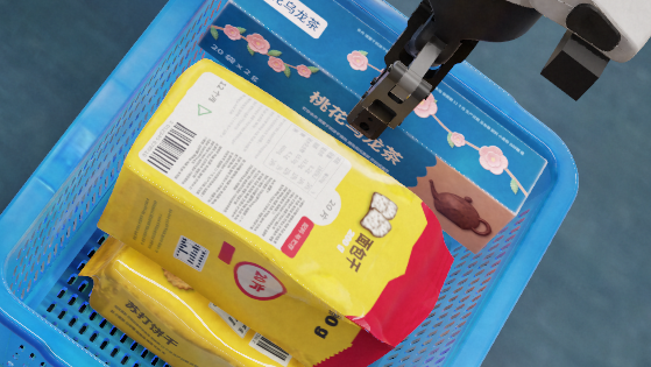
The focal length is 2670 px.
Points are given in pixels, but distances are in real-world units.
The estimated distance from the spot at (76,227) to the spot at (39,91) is 10cm.
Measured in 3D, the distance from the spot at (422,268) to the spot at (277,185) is 10cm.
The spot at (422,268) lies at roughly 153cm from the camera.
